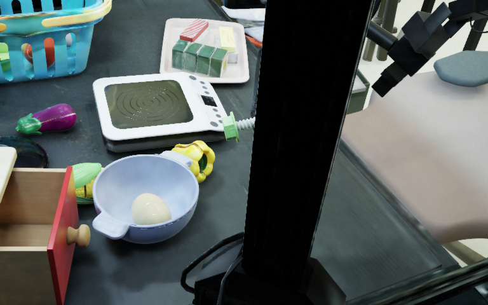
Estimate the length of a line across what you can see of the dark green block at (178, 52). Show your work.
Actual span ≈ 5.0 cm
Edge pixels: (175, 68), (182, 40)
Apparent span = √((182 - 175)² + (68 - 40)²) = 29 px
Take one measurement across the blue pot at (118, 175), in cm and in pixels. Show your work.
Actual span ≈ 12.0 cm
Edge pixels: (92, 197), (198, 197)
Apparent span = 198 - 92 = 106 px
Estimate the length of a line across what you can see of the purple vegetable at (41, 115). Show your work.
Actual span ≈ 7.3 cm
Edge pixels: (17, 122), (71, 107)
Apparent span = √((71 - 17)² + (122 - 107)²) = 56 px
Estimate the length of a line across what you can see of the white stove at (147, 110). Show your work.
Actual span ≈ 18.6 cm
Edge pixels: (97, 116), (221, 102)
Apparent span = √((221 - 97)² + (116 - 102)²) = 125 px
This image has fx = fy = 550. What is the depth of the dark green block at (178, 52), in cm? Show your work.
Distance from the camera = focal length · actual span / apparent span = 550 · 5.0 / 29 = 94.8 cm
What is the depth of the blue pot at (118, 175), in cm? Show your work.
Distance from the camera = focal length · actual span / apparent span = 550 · 12.0 / 106 = 62.3 cm
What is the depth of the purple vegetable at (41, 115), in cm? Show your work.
Distance from the camera = focal length · actual span / apparent span = 550 · 7.3 / 56 = 71.7 cm
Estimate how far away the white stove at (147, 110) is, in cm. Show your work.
Distance from the camera = focal length · actual span / apparent span = 550 · 18.6 / 125 = 81.8 cm
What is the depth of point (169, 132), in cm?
75.7
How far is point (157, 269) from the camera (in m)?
0.617
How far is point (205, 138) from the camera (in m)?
0.784
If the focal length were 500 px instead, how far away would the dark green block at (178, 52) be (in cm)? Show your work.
Distance from the camera = focal length · actual span / apparent span = 500 · 5.0 / 29 = 86.2 cm
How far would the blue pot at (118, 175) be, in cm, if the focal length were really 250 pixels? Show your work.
Distance from the camera = focal length · actual span / apparent span = 250 · 12.0 / 106 = 28.3 cm
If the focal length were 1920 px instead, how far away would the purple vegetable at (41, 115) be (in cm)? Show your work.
Distance from the camera = focal length · actual span / apparent span = 1920 · 7.3 / 56 = 250.3 cm
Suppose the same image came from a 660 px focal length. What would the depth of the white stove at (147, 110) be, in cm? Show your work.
Distance from the camera = focal length · actual span / apparent span = 660 · 18.6 / 125 = 98.2 cm
